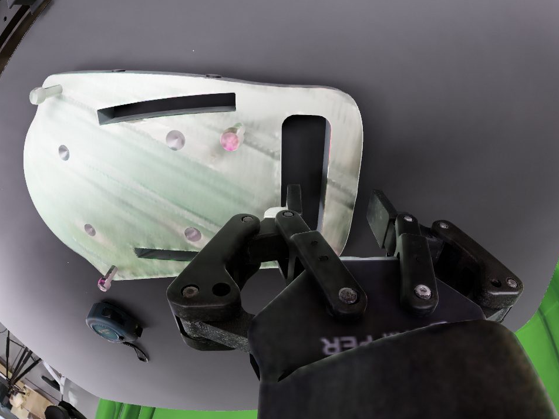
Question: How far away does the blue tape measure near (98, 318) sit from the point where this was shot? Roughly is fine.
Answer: Roughly 24 centimeters from the viewpoint.

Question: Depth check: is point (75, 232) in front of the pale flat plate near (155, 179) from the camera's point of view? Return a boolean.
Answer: False

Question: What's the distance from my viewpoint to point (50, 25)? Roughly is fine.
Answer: 11 centimeters.

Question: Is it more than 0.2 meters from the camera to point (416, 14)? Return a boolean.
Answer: False

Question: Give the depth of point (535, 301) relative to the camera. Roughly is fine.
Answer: It's roughly 28 centimeters from the lens.

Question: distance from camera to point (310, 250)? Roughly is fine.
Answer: It's about 9 centimeters away.

